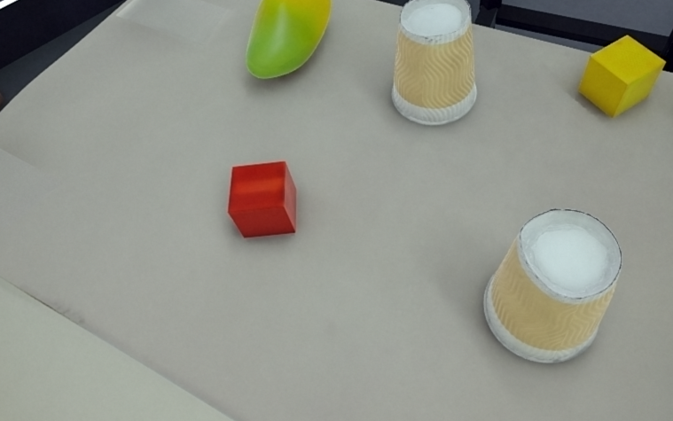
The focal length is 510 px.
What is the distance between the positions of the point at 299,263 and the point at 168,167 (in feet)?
0.489

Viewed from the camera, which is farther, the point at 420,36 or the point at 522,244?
the point at 420,36

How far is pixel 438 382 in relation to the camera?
315mm

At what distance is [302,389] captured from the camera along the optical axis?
326 mm

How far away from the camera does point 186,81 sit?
1.591 ft

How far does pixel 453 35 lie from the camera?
0.354 metres

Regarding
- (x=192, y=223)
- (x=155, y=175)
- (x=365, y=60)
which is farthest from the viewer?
(x=365, y=60)

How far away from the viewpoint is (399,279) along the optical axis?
35.3 centimetres

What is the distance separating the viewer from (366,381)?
0.322 metres

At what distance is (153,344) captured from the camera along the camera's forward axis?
0.356 metres

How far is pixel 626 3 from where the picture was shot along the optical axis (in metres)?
1.541

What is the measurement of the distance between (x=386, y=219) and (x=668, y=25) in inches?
61.38

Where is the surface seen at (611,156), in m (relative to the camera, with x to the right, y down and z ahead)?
(0.208, -0.041, 0.377)

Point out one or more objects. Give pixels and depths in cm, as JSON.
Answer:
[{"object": "yellow block", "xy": [606, 81], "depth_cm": 37.9}, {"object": "red block", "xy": [265, 209], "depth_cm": 35.4}, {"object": "paper cup", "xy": [445, 26], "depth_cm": 36.2}, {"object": "yellow green mango", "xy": [307, 5], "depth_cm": 44.6}]

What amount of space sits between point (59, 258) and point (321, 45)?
0.937 feet

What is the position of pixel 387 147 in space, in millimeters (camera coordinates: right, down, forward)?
(42, -51, 412)

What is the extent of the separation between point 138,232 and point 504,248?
27.3cm

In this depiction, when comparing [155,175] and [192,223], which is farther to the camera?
[155,175]
